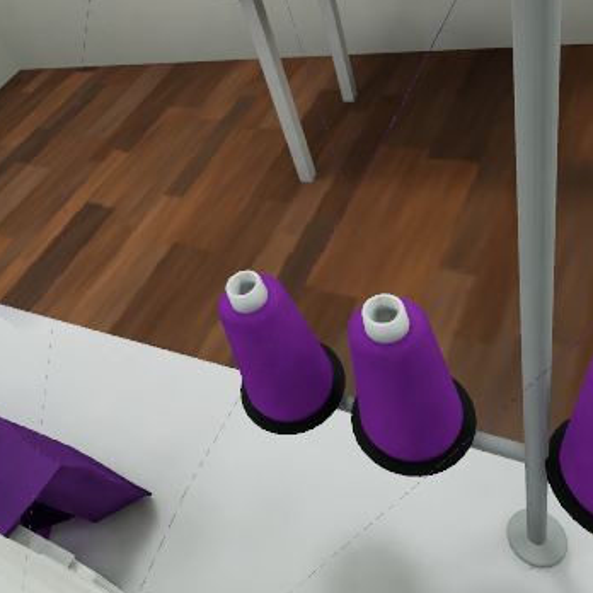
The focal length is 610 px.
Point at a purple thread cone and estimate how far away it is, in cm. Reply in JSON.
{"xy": [420, 403], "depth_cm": 36.9}
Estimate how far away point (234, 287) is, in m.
0.412
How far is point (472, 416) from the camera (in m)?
0.419
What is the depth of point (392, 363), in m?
0.347
